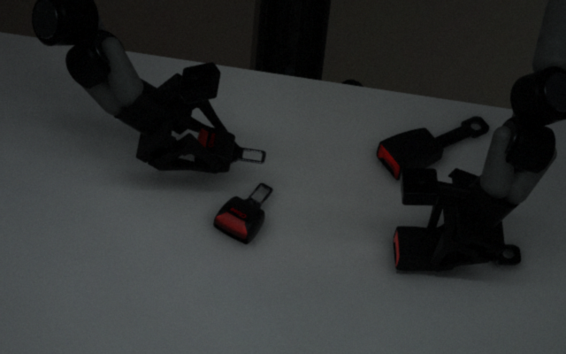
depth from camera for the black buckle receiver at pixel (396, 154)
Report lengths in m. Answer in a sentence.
The z-distance from the camera to the black buckle receiver at pixel (396, 154) is 2.82 metres.
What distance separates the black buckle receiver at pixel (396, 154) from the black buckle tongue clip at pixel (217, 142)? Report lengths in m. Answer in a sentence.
Going straight from the black buckle receiver at pixel (396, 154) to the black buckle tongue clip at pixel (217, 142) covers 0.23 metres.
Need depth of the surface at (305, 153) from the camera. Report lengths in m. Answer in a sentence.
Seen from the camera, the surface at (305, 153) lies at a depth of 2.85 metres.
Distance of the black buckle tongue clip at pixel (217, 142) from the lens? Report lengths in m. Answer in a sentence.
The black buckle tongue clip at pixel (217, 142) sits 2.75 metres from the camera.
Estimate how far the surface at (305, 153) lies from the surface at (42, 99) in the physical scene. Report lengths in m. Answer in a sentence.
A string stretched from the surface at (42, 99) to the surface at (305, 153) would measure 0.35 metres.
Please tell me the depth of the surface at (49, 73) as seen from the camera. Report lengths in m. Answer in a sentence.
Seen from the camera, the surface at (49, 73) lies at a depth of 2.91 metres.
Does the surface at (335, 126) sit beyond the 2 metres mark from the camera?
Yes
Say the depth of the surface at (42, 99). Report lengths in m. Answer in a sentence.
Relative to the camera, the surface at (42, 99) sits at a depth of 2.88 metres.
